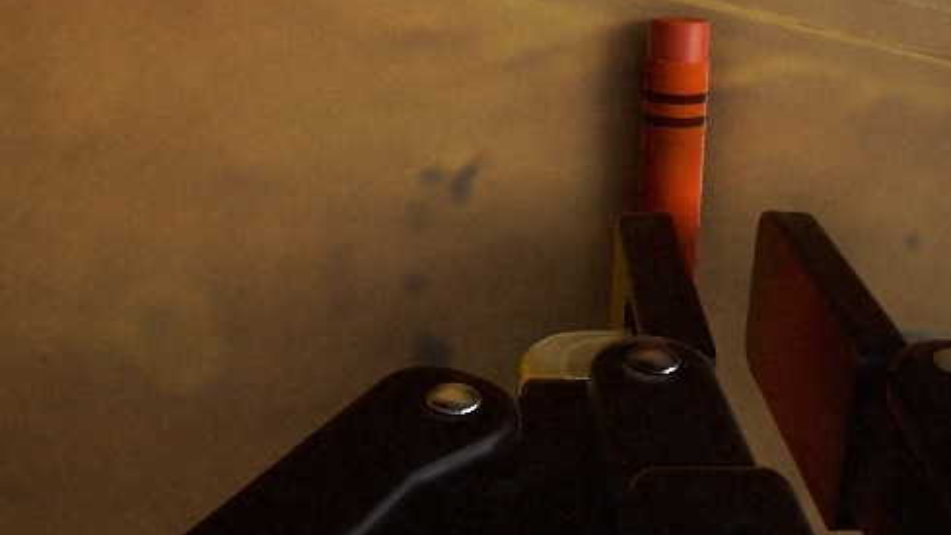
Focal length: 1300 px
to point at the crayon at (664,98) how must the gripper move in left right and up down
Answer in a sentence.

Correction is 0.5 cm left and 2.2 cm up.

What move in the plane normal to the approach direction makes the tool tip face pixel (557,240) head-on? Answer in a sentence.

Slide 1.8 cm left and 0.0 cm up.

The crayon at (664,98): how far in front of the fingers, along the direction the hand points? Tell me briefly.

0.7 cm more.

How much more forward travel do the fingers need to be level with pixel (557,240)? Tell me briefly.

1.1 cm ahead.

